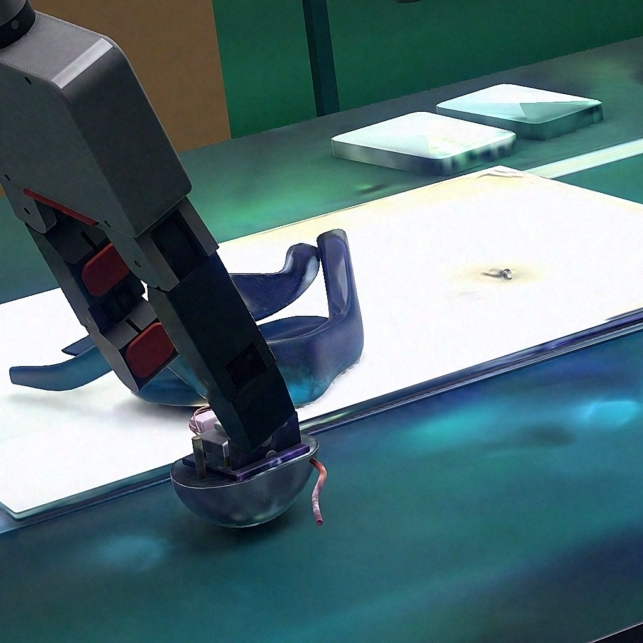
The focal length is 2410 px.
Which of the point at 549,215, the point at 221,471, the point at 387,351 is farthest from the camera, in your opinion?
the point at 549,215

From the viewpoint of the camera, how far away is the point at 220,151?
259.1cm

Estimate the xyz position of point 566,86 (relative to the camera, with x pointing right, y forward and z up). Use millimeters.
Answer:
(271, 2674, 260)

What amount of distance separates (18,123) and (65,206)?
2.58 inches

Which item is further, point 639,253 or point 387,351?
point 639,253

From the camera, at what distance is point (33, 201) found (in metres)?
1.464

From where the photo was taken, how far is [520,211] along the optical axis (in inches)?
85.47

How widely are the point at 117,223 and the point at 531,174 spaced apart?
971 millimetres

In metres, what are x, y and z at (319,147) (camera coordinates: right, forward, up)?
(-0.002, 2.551, 0.184)

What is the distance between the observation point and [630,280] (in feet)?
6.360

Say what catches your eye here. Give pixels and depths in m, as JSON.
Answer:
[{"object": "grey cover", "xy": [226, 490], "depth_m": 1.538}, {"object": "white box", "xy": [463, 145], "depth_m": 2.403}]

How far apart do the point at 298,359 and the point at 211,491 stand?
0.229 m

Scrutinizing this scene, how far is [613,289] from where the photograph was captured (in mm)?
1921

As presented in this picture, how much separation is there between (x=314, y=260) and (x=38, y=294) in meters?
0.333

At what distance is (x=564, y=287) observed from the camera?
1.941 m

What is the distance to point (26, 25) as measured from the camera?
135.1 cm

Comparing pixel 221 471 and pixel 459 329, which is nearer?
pixel 221 471

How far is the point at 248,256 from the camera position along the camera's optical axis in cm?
214.2
